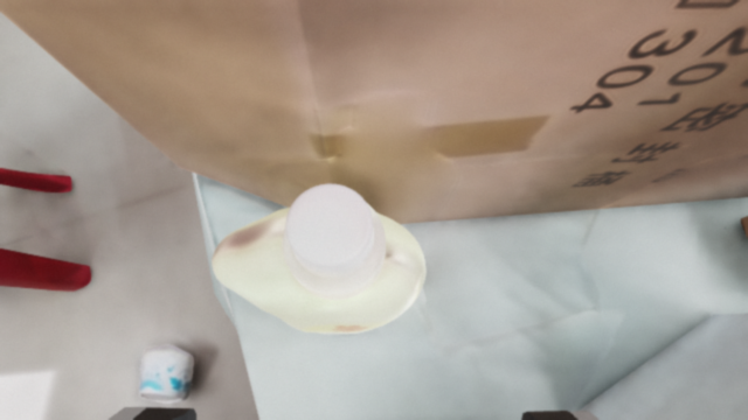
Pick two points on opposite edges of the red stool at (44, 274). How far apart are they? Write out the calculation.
True size ≈ 7.5 cm
Edge pixels: (43, 289), (46, 257)
Size in pixels = √((46 − 43)² + (289 − 257)²) = 32 px
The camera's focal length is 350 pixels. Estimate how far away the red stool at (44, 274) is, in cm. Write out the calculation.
Depth = focal length × true size / size in pixels = 350 × 7.5 / 32 = 82.0 cm
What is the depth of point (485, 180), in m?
0.329
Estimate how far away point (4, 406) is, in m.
0.810
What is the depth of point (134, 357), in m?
0.852
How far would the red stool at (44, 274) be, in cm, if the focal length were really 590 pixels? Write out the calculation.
Depth = focal length × true size / size in pixels = 590 × 7.5 / 32 = 138.3 cm
